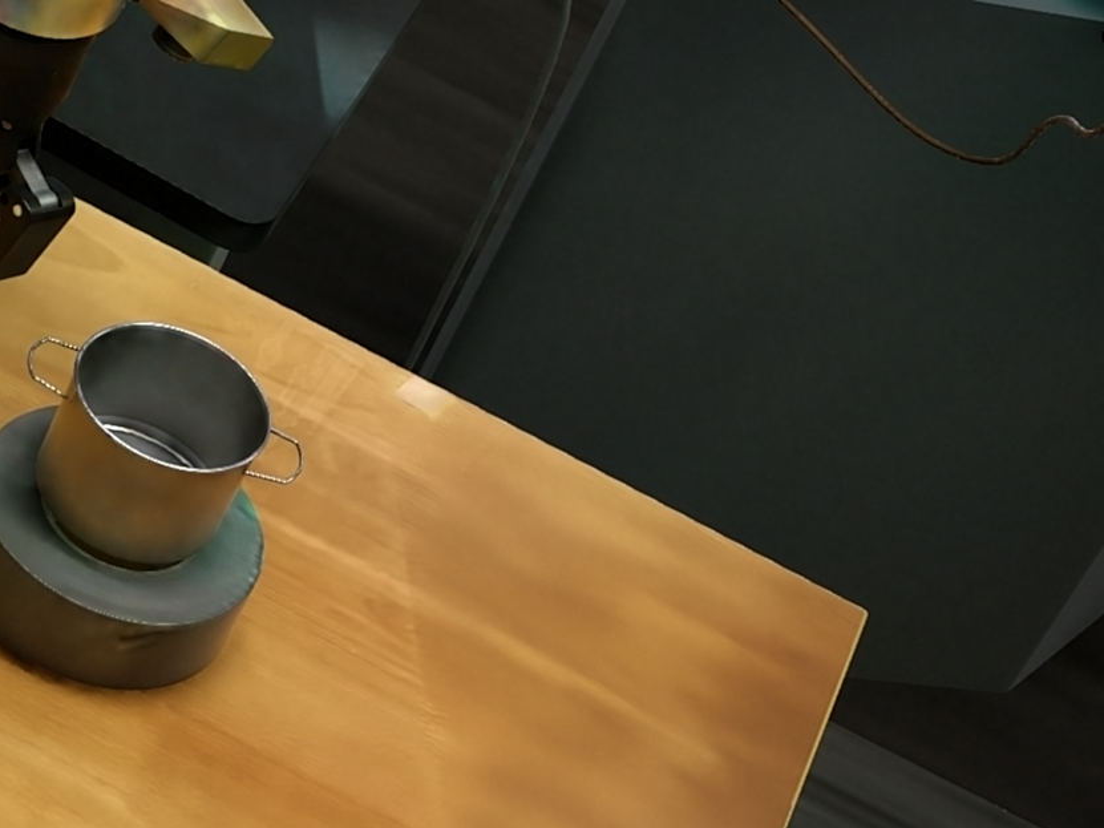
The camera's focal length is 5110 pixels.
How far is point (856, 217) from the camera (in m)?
3.359
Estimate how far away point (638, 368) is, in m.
3.423
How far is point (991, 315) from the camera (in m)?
3.459
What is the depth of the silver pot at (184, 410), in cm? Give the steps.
True size ≈ 11.2 cm
Opposite edges: (45, 502), (234, 357)
Size in the image = √((234 − 45)² + (502 − 357)²) = 238 px
Distance = focal length × true size ÷ size in the image = 5110 × 11.2 ÷ 238 = 240.5 cm
